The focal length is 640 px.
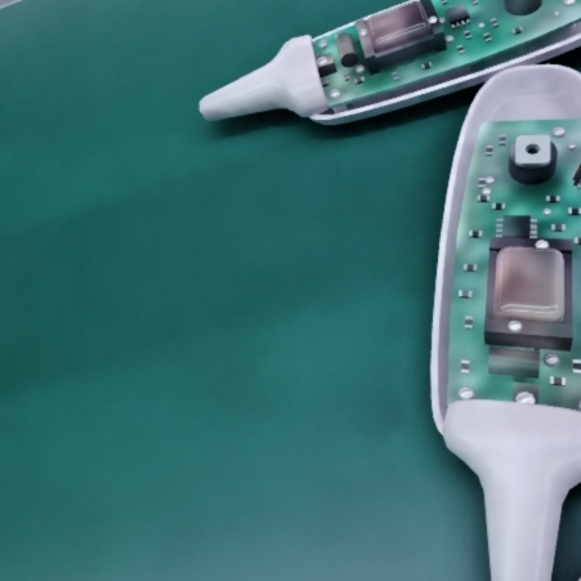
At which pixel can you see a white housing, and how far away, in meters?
(523, 25), 0.152 meters

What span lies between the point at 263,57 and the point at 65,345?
10.2 centimetres

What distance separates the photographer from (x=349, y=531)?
0.121 m

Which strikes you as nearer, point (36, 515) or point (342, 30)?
point (36, 515)

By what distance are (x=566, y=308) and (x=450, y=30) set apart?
0.275ft

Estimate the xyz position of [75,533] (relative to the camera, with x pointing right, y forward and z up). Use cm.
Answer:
(-4.4, 13.6, -5.0)

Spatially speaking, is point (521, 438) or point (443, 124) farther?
point (443, 124)

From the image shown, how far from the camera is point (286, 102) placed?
16.3 centimetres

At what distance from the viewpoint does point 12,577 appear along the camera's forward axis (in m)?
0.136

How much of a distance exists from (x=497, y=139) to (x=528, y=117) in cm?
1.6

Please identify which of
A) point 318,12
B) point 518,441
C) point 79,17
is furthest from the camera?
point 79,17

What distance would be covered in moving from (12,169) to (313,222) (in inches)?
4.10

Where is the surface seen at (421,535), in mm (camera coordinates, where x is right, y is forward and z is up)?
(24, 117, -44)

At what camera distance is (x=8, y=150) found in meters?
0.203

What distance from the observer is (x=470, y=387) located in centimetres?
11.7

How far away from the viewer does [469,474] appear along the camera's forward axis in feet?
0.392

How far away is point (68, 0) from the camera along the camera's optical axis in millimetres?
237

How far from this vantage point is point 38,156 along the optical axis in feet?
0.648
